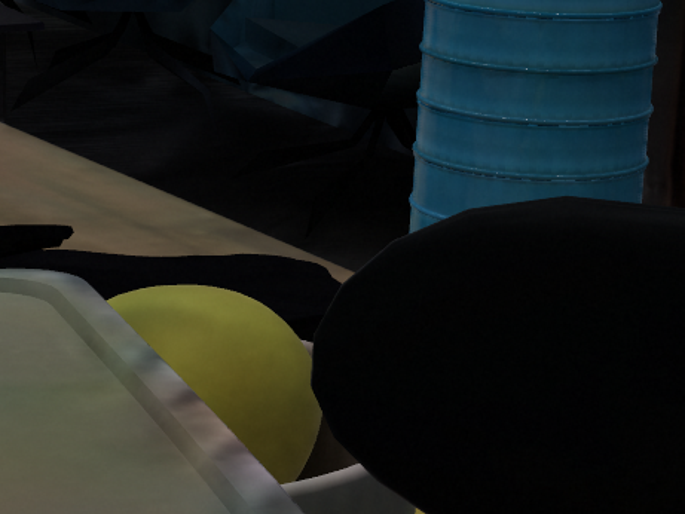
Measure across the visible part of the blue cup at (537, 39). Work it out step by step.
Real span ≈ 7.0 cm
Edge pixels: (423, 34), (655, 45)
Apparent span = √((655 - 423)² + (45 - 34)²) = 232 px
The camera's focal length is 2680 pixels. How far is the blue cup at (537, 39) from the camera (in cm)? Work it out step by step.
Distance = focal length · real span / apparent span = 2680 · 7.0 / 232 = 80.9 cm
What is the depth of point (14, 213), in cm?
104.2
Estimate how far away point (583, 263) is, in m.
0.262
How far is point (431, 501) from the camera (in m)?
0.274
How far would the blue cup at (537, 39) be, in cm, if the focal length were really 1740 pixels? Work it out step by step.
Distance = focal length · real span / apparent span = 1740 · 7.0 / 232 = 52.5 cm
